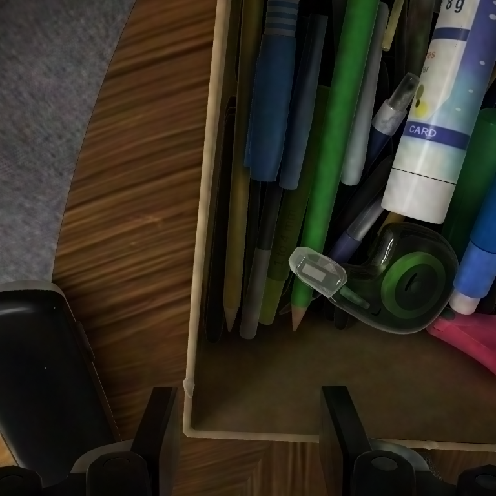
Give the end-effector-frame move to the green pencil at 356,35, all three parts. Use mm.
right by 36 millimeters, up by 111 millimeters, forward by 55 millimeters
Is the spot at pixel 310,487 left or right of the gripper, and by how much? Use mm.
right by 41 millimeters
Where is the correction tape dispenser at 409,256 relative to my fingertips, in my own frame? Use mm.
right by 67 millimeters, up by 28 millimeters, forward by 89 millimeters
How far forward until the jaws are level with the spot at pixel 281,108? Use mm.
~62 millimeters
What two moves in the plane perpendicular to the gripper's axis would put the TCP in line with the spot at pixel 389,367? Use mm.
right by 63 millimeters, down by 24 millimeters
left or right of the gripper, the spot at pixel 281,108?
right
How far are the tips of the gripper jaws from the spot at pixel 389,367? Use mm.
~117 millimeters
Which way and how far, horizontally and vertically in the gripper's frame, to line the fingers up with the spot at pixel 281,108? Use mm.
right by 11 millimeters, up by 87 millimeters
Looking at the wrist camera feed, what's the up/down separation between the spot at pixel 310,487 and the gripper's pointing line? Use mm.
down by 154 millimeters
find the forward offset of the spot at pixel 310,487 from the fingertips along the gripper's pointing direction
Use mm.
~204 millimeters
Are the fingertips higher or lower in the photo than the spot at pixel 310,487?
higher
